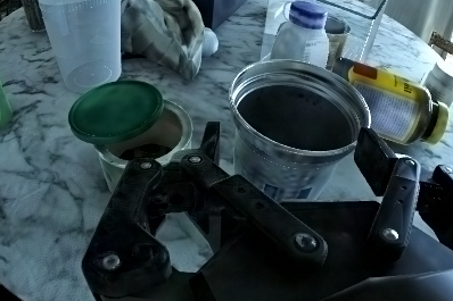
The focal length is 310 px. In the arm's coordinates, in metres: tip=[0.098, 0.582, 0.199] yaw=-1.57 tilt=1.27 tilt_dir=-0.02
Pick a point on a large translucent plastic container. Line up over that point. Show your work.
Large translucent plastic container: pixel (80, 35)
Where the gripper would land: (259, 224)
Error right in the image: about -0.207 m
Error up in the image: about 0.168 m
Image right, in the arm's axes = (cos(yaw), sin(yaw)) = (cos(-1.57), sin(-1.57)) = (0.001, -1.000)
Image up, in the arm's axes = (-sin(yaw), cos(yaw)) = (1.000, 0.001)
Move = error right * image right + error up * image up = -0.207 * (0.001, -1.000) + 0.168 * (1.000, 0.001) = (0.168, 0.207) m
Target = tip + move = (0.098, 0.582) + (0.168, 0.207) = (0.266, 0.789) m
Distance to move = sqrt(0.168^2 + 0.207^2) = 0.267 m
Already lined up (within 0.02 m)? 0.267 >= 0.02, so no
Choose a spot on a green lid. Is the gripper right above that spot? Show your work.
Green lid: pixel (133, 110)
Where the gripper would land: (259, 224)
Error right in the image: about -0.112 m
Error up in the image: about 0.065 m
Image right, in the arm's axes = (cos(yaw), sin(yaw)) = (cos(-1.57), sin(-1.57)) = (0.001, -1.000)
Image up, in the arm's axes = (-sin(yaw), cos(yaw)) = (1.000, 0.001)
Move = error right * image right + error up * image up = -0.112 * (0.001, -1.000) + 0.065 * (1.000, 0.001) = (0.065, 0.112) m
Target = tip + move = (0.098, 0.582) + (0.065, 0.112) = (0.163, 0.694) m
Distance to move = sqrt(0.065^2 + 0.112^2) = 0.129 m
Lined up (within 0.02 m)? 0.129 >= 0.02, so no
